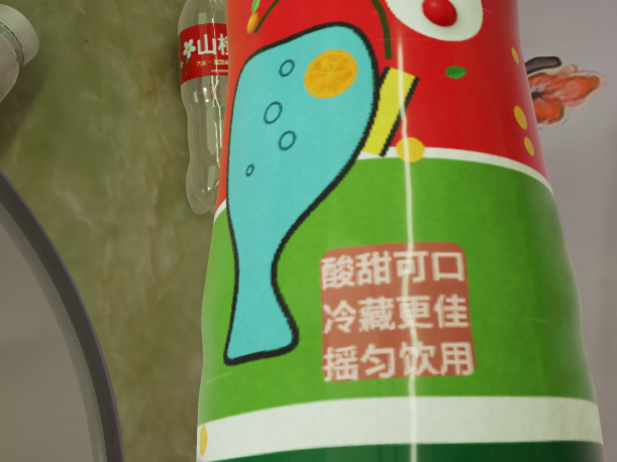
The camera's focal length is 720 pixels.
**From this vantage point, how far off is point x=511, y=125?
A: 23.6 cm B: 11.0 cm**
B

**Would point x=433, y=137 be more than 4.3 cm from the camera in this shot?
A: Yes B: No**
A

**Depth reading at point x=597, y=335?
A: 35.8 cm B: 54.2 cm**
B

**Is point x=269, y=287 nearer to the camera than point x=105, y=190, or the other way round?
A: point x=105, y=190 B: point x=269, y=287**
B

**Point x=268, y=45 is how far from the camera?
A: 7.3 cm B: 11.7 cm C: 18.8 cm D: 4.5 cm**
B

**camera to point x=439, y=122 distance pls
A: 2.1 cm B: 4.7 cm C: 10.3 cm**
C

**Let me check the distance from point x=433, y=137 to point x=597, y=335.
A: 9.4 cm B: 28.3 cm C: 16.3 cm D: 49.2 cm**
D

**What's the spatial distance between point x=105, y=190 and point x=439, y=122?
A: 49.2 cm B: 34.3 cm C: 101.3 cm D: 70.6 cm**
A

